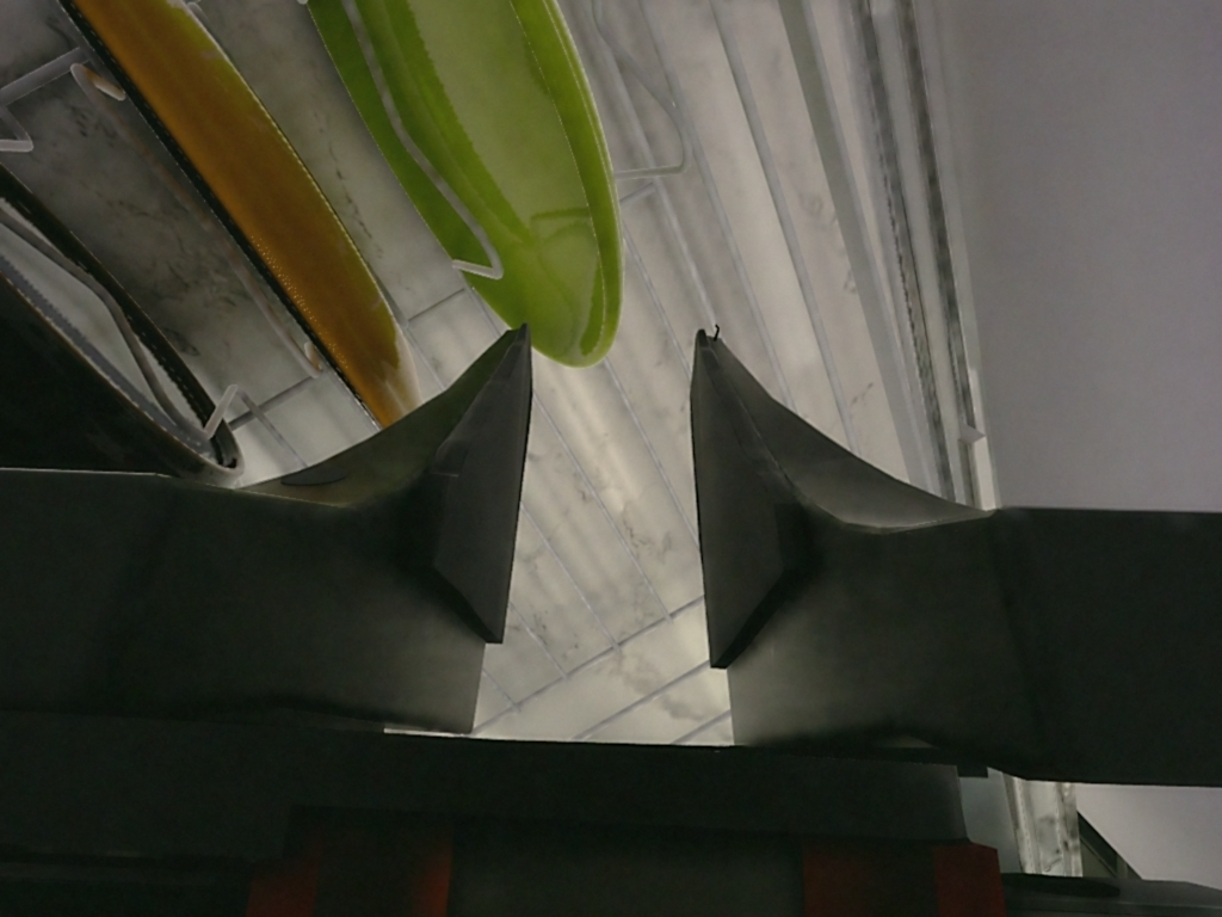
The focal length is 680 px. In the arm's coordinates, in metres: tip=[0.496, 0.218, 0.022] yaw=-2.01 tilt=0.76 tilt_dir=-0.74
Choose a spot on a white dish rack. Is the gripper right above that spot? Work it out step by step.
White dish rack: at (93, 93)
Spot straight below the gripper: (539, 254)
Offset right in the picture ≈ -0.099 m
Offset up in the picture ≈ 0.040 m
Picture right, in the arm's axes = (cos(yaw), sin(yaw)) = (cos(-2.01), sin(-2.01)) = (-0.425, -0.905)
Picture up, in the arm's axes = (-sin(yaw), cos(yaw)) = (0.905, -0.425)
Move = offset right × picture right + offset up × picture up = -0.099 × (-0.425, -0.905) + 0.040 × (0.905, -0.425) = (0.078, 0.073) m
New position = tip + move = (0.496, 0.218) + (0.078, 0.073) = (0.574, 0.291) m
Distance to move = √(0.078² + 0.073²) = 0.107 m
Lined up (within 0.02 m)? 0.107 ≥ 0.02, so no
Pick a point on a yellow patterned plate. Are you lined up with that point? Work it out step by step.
Yellow patterned plate: at (156, 65)
Spot straight below the gripper: (539, 254)
Offset right in the picture ≈ -0.072 m
Offset up in the picture ≈ 0.042 m
Picture right, in the arm's axes = (cos(yaw), sin(yaw)) = (cos(-2.01), sin(-2.01)) = (-0.425, -0.905)
Picture up, in the arm's axes = (-sin(yaw), cos(yaw)) = (0.905, -0.425)
Move = offset right × picture right + offset up × picture up = -0.072 × (-0.425, -0.905) + 0.042 × (0.905, -0.425) = (0.069, 0.047) m
New position = tip + move = (0.496, 0.218) + (0.069, 0.047) = (0.565, 0.265) m
Distance to move = √(0.069² + 0.047²) = 0.083 m
Lined up (within 0.02 m)? 0.083 ≥ 0.02, so no
